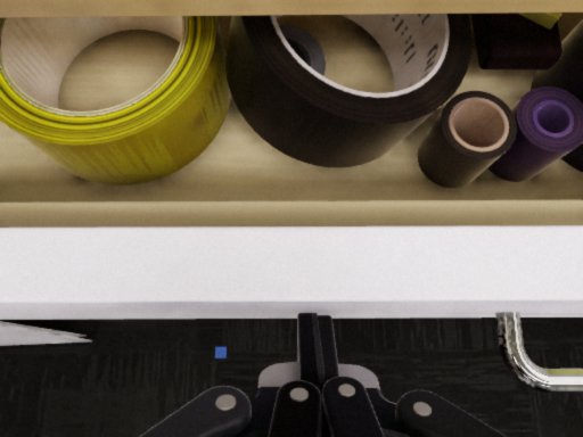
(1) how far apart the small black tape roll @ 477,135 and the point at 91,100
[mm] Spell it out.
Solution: two hundred one millimetres
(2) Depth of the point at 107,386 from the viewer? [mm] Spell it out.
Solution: eight hundred eighty-three millimetres
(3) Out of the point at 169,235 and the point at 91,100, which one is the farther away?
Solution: the point at 91,100
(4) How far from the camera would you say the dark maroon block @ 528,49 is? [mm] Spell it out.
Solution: two hundred one millimetres
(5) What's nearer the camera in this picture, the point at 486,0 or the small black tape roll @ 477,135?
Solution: the point at 486,0
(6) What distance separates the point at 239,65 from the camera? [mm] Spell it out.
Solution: one hundred eighty-eight millimetres
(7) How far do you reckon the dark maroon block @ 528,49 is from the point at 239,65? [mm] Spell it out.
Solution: one hundred thirty-one millimetres
